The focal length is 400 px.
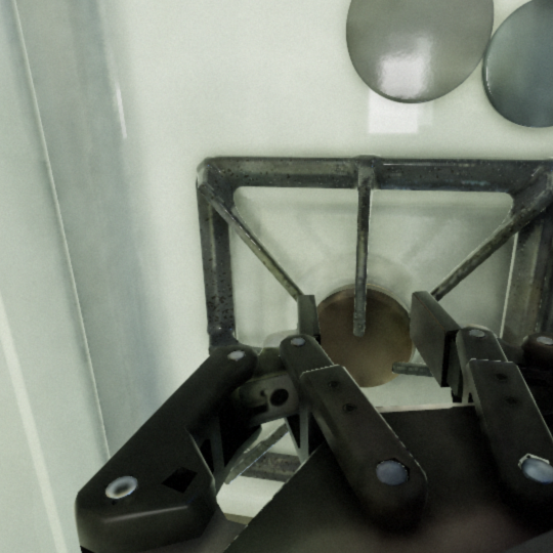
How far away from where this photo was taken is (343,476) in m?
0.08

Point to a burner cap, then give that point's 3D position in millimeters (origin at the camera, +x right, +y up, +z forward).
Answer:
[416, 53], at (78, 124, 210)

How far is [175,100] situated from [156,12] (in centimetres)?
5.2

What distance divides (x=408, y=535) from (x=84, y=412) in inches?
6.76

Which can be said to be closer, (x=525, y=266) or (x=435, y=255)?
(x=525, y=266)

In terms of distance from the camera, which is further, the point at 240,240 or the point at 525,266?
the point at 240,240

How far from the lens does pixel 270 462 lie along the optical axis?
0.34m

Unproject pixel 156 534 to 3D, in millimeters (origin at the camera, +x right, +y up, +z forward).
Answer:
(-20, -44, 74)

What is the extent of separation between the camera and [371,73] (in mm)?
220

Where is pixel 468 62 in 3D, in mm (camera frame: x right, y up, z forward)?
(106, 118, 206)

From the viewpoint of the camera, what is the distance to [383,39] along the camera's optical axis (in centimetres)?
21.2

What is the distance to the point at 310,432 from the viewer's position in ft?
0.33

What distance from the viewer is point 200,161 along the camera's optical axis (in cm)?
27.3

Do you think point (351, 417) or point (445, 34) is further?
point (445, 34)

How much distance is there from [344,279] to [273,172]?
0.10m

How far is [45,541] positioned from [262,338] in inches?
7.23

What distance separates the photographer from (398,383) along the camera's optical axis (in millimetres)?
326

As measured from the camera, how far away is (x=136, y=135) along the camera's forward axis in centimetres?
27.8
